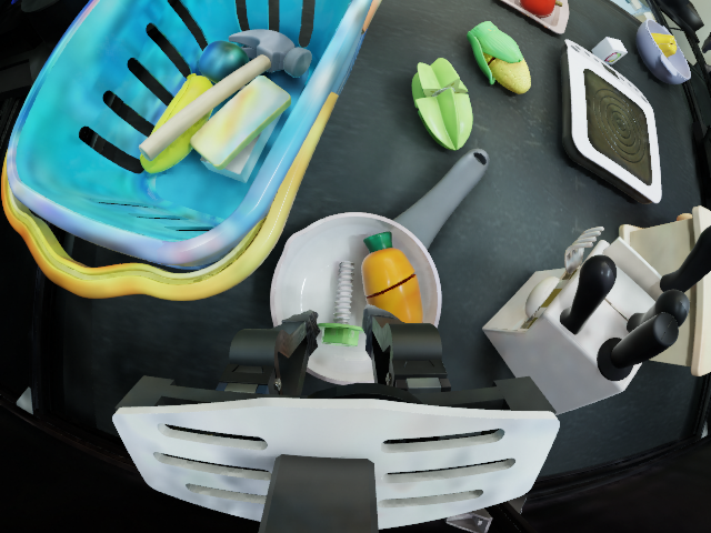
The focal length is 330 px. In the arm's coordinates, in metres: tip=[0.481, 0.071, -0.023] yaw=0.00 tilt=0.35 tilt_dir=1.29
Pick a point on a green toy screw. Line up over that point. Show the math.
Green toy screw: pixel (339, 333)
Spot straight below the gripper: (339, 313)
Error right in the image ≈ -0.001 m
Error up in the image ≈ -0.013 m
Image right, in the arm's axes = (cos(yaw), sin(yaw)) = (cos(0.00), sin(0.00)) = (1.000, 0.000)
Image up, in the arm's axes = (-sin(yaw), cos(yaw)) = (0.000, 1.000)
Move = error right × image right + error up × image up = -0.001 × (1.000, 0.000) + (-0.013) × (0.000, 1.000) = (-0.001, -0.013) m
New position = tip + move = (0.481, 0.071) + (-0.001, -0.013) = (0.480, 0.058) m
Length of the move = √((-0.001)² + (-0.013)²) = 0.013 m
Lined up before the move (within 0.02 m)? 0.013 < 0.02, so yes
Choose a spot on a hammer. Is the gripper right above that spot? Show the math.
Hammer: pixel (273, 46)
Spot straight below the gripper: (339, 313)
Error right in the image ≈ -0.058 m
Error up in the image ≈ 0.212 m
Image right, in the arm's axes = (cos(yaw), sin(yaw)) = (cos(0.00), sin(0.00)) = (1.000, 0.000)
Image up, in the arm's axes = (-sin(yaw), cos(yaw)) = (0.000, 1.000)
Move = error right × image right + error up × image up = -0.058 × (1.000, 0.000) + 0.212 × (0.000, 1.000) = (-0.058, 0.212) m
New position = tip + move = (0.481, 0.071) + (-0.058, 0.212) = (0.423, 0.283) m
Length of the move = √((-0.058)² + 0.212²) = 0.220 m
Lined up (within 0.02 m)? 0.220 ≥ 0.02, so no
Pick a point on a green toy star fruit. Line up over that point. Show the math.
Green toy star fruit: pixel (442, 127)
Spot straight below the gripper: (339, 313)
Error right in the image ≈ 0.080 m
Error up in the image ≈ 0.144 m
Image right, in the arm's axes = (cos(yaw), sin(yaw)) = (cos(0.00), sin(0.00)) = (1.000, 0.000)
Image up, in the arm's axes = (-sin(yaw), cos(yaw)) = (0.000, 1.000)
Move = error right × image right + error up × image up = 0.080 × (1.000, 0.000) + 0.144 × (0.000, 1.000) = (0.080, 0.144) m
New position = tip + move = (0.481, 0.071) + (0.080, 0.144) = (0.561, 0.215) m
Length of the move = √(0.080² + 0.144²) = 0.165 m
Lined up before the move (within 0.02 m)? 0.165 ≥ 0.02, so no
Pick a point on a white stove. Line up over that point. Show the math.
White stove: pixel (596, 98)
Spot straight below the gripper: (339, 313)
Error right in the image ≈ 0.265 m
Error up in the image ≈ 0.213 m
Image right, in the arm's axes = (cos(yaw), sin(yaw)) = (cos(0.00), sin(0.00)) = (1.000, 0.000)
Image up, in the arm's axes = (-sin(yaw), cos(yaw)) = (0.000, 1.000)
Move = error right × image right + error up × image up = 0.265 × (1.000, 0.000) + 0.213 × (0.000, 1.000) = (0.265, 0.213) m
New position = tip + move = (0.481, 0.071) + (0.265, 0.213) = (0.746, 0.284) m
Length of the move = √(0.265² + 0.213²) = 0.340 m
Lined up before the move (within 0.02 m)? 0.340 ≥ 0.02, so no
